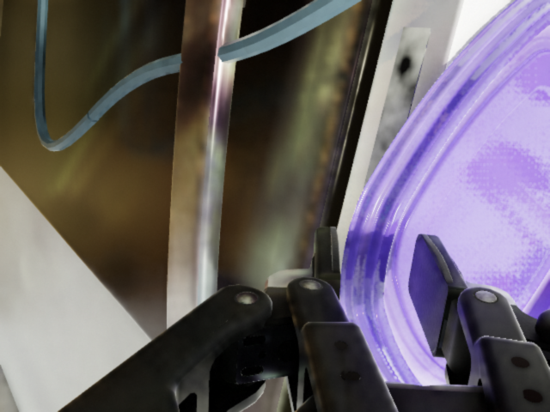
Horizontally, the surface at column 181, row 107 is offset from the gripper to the left.
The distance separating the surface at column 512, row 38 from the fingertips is 0.09m.
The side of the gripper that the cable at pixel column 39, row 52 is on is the left.
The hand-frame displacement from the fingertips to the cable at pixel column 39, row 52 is 0.24m left, 0.04m up and 0.30m forward.
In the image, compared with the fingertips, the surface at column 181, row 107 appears higher.
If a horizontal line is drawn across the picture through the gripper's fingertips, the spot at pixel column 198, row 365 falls below it.
